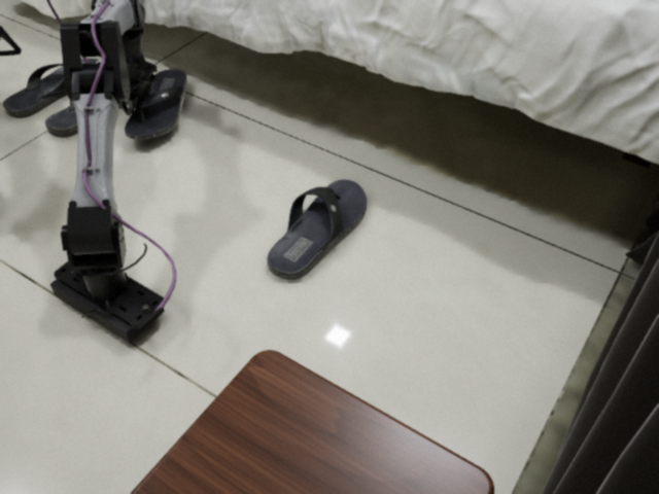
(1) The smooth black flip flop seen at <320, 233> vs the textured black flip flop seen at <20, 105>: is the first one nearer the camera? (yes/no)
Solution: yes
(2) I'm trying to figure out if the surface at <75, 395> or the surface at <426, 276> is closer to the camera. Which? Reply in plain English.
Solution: The surface at <75, 395>, I think.
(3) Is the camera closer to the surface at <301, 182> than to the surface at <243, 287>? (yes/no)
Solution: no
